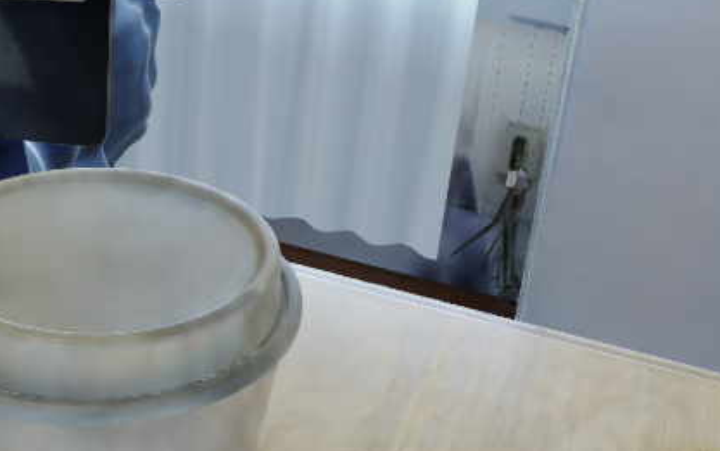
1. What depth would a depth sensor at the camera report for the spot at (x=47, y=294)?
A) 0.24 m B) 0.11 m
A
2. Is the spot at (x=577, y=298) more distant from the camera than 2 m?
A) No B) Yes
A
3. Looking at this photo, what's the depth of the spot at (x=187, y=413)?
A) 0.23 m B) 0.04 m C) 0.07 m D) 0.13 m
A
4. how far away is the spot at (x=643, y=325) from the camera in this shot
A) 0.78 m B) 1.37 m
B
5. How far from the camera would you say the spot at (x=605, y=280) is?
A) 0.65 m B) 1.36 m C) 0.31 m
B
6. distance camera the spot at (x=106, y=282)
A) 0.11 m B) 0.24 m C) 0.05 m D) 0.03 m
B
